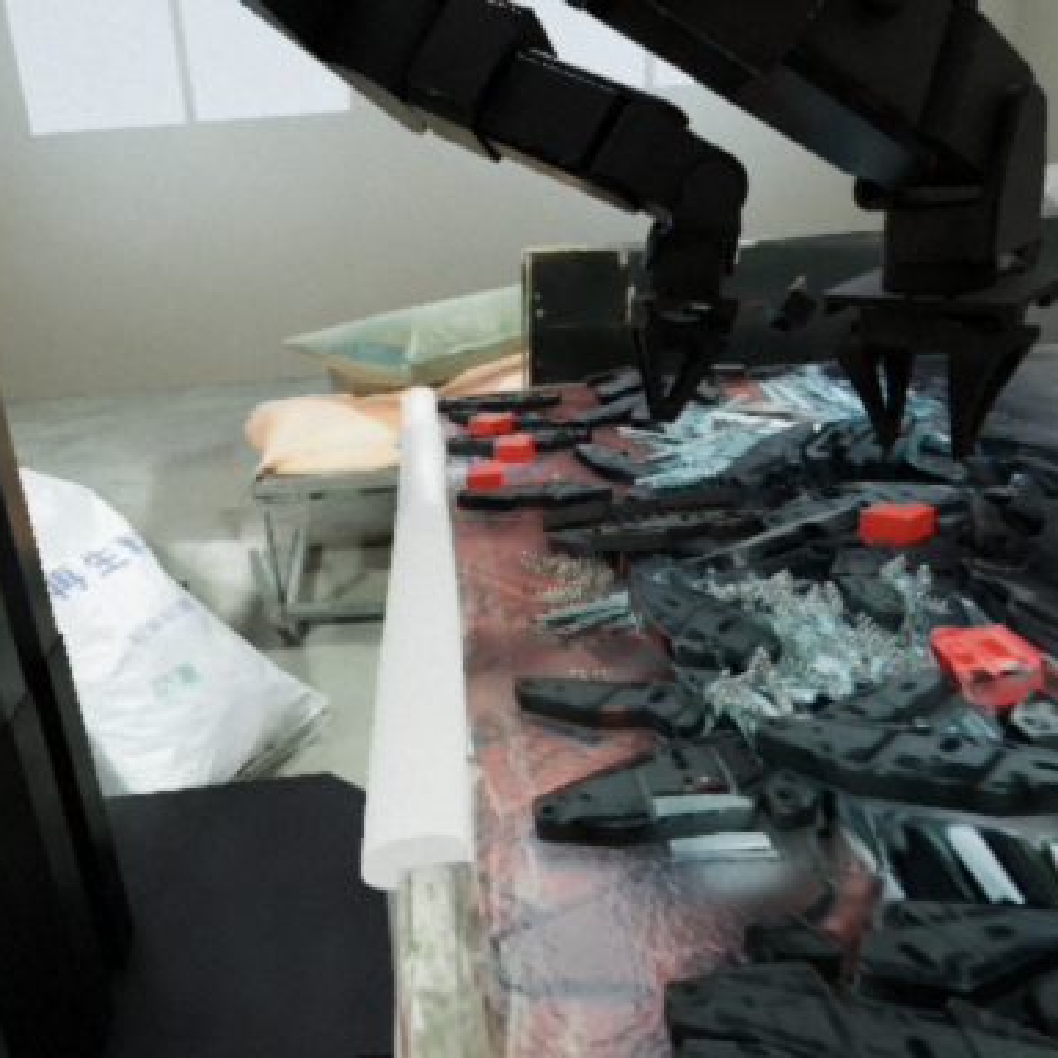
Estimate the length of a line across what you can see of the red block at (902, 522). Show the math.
True span ≈ 4.4 cm
Opposite edges: (860, 522), (933, 522)
Span in the image = 933 - 860 = 73 px
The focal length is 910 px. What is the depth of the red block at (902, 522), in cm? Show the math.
Distance = focal length * true span / span in the image = 910 * 4.4 / 73 = 54.8 cm
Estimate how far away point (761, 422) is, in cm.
84.6
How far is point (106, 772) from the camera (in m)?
1.34
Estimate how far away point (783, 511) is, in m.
0.60
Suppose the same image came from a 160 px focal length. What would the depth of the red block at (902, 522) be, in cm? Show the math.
Distance = focal length * true span / span in the image = 160 * 4.4 / 73 = 9.6 cm
